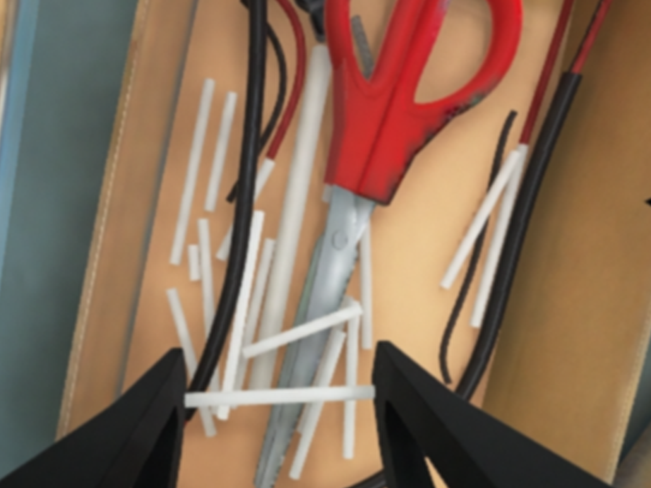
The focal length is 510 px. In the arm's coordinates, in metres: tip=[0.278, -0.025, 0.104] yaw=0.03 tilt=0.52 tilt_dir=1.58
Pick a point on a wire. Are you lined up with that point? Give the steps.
Wire: at (268, 134)
Spot straight below the gripper: (275, 344)
Offset right in the image: about -0.002 m
Offset up in the image: about 0.067 m
Image right, in the arm's axes = (cos(yaw), sin(yaw)) = (cos(0.03), sin(0.03)) = (1.000, 0.030)
Image up, in the arm's axes = (-sin(yaw), cos(yaw)) = (-0.030, 1.000)
Move = offset right * image right + offset up * image up = -0.002 * (1.000, 0.030) + 0.067 * (-0.030, 1.000) = (-0.004, 0.067) m
Goal = tip + move = (0.278, -0.025) + (-0.004, 0.067) = (0.274, 0.042) m
Length of the move = sqrt((-0.004)^2 + 0.067^2) = 0.067 m
Lined up (within 0.02 m)? 0.067 >= 0.02, so no
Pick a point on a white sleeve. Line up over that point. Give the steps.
White sleeve: at (504, 218)
Spot straight below the gripper: (275, 344)
Offset right in the image: about 0.075 m
Offset up in the image: about 0.040 m
Image right, in the arm's axes = (cos(yaw), sin(yaw)) = (cos(0.03), sin(0.03)) = (1.000, 0.030)
Image up, in the arm's axes = (-sin(yaw), cos(yaw)) = (-0.030, 1.000)
Move = offset right * image right + offset up * image up = 0.075 * (1.000, 0.030) + 0.040 * (-0.030, 1.000) = (0.074, 0.042) m
Goal = tip + move = (0.278, -0.025) + (0.074, 0.042) = (0.352, 0.017) m
Length of the move = sqrt(0.074^2 + 0.042^2) = 0.085 m
Lined up already (within 0.02 m)? 0.085 >= 0.02, so no
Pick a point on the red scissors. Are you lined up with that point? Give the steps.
Red scissors: at (365, 122)
Spot straight below the gripper: (275, 344)
Offset right in the image: about 0.027 m
Offset up in the image: about 0.067 m
Image right, in the arm's axes = (cos(yaw), sin(yaw)) = (cos(0.03), sin(0.03)) = (1.000, 0.030)
Image up, in the arm's axes = (-sin(yaw), cos(yaw)) = (-0.030, 1.000)
Move = offset right * image right + offset up * image up = 0.027 * (1.000, 0.030) + 0.067 * (-0.030, 1.000) = (0.025, 0.068) m
Goal = tip + move = (0.278, -0.025) + (0.025, 0.068) = (0.303, 0.043) m
Length of the move = sqrt(0.025^2 + 0.068^2) = 0.072 m
Lined up (within 0.02 m)? 0.072 >= 0.02, so no
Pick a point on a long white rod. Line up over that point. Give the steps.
Long white rod: at (292, 216)
Spot straight below the gripper: (275, 344)
Offset right in the image: about 0.006 m
Offset up in the image: about 0.040 m
Image right, in the arm's axes = (cos(yaw), sin(yaw)) = (cos(0.03), sin(0.03)) = (1.000, 0.030)
Image up, in the arm's axes = (-sin(yaw), cos(yaw)) = (-0.030, 1.000)
Move = offset right * image right + offset up * image up = 0.006 * (1.000, 0.030) + 0.040 * (-0.030, 1.000) = (0.005, 0.040) m
Goal = tip + move = (0.278, -0.025) + (0.005, 0.040) = (0.283, 0.015) m
Length of the move = sqrt(0.005^2 + 0.040^2) = 0.040 m
Lined up already (within 0.02 m)? 0.040 >= 0.02, so no
